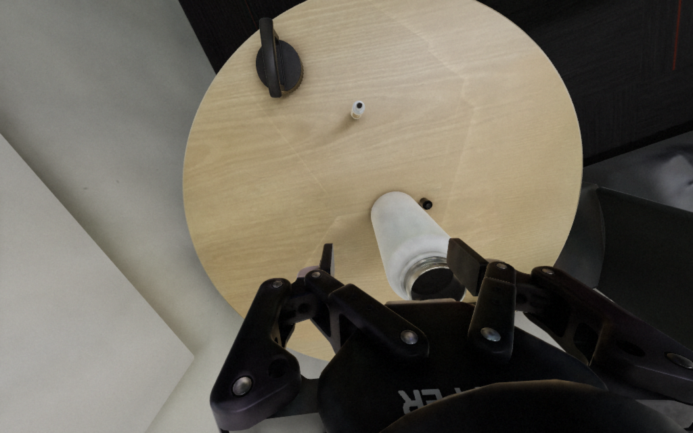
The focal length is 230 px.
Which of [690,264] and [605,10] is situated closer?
[690,264]

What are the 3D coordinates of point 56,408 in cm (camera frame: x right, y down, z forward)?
(-30.9, 20.5, 24.2)

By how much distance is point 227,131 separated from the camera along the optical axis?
392 mm

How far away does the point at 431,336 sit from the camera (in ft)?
0.260

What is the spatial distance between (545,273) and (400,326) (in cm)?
8.4

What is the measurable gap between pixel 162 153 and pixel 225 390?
0.640 metres

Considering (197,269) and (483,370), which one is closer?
(483,370)

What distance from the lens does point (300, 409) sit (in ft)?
0.211

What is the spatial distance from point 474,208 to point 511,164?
97mm

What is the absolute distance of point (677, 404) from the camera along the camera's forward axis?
0.207 feet

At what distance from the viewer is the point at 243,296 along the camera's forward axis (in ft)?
1.686

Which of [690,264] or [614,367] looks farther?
[690,264]

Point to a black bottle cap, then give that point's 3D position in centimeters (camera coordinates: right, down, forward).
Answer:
[274, 69], at (-9.6, -19.7, 30.3)

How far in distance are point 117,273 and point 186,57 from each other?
79.3cm

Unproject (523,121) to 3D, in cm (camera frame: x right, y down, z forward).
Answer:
(29.9, -16.1, 38.3)

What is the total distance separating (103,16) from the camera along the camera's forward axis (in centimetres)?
50.6

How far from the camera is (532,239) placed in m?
0.458

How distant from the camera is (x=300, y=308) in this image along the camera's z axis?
11.1 cm
